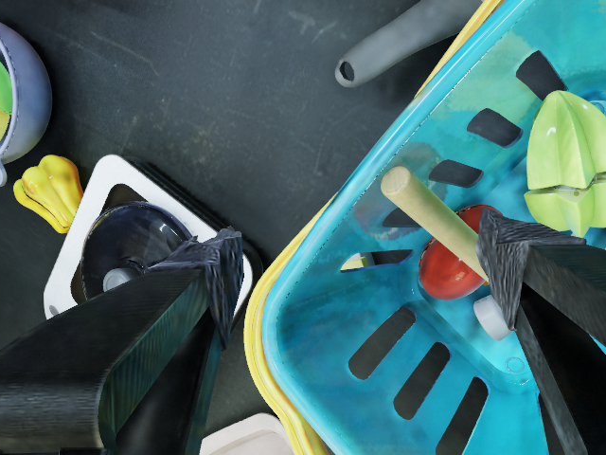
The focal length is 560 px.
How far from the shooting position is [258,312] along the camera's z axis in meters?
0.27

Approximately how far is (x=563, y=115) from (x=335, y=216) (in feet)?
0.43

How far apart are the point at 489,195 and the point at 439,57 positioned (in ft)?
0.29

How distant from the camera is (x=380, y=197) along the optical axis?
10.02 inches

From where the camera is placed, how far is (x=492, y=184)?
0.34 m

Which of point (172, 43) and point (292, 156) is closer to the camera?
point (292, 156)

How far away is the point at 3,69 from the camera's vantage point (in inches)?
18.41

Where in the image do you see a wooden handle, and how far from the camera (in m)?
(441,227), 0.248 m

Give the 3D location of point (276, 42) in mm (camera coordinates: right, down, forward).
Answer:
(-18, -127, 383)

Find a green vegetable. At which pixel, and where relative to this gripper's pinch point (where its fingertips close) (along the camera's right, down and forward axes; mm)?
[568,157], offset (119, -36, 129)

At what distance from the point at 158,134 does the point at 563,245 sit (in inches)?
14.63

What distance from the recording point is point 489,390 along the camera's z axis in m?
0.35

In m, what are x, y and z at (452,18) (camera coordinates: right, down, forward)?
(0.082, -0.115, 0.303)

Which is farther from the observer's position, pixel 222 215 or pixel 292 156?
pixel 222 215

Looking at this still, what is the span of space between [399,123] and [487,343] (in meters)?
0.19

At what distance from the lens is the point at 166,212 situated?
395mm

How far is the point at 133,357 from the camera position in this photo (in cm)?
8.3

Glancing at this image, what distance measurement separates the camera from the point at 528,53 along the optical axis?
9.23 inches

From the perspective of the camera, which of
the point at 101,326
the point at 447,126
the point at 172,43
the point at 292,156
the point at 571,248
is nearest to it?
the point at 101,326
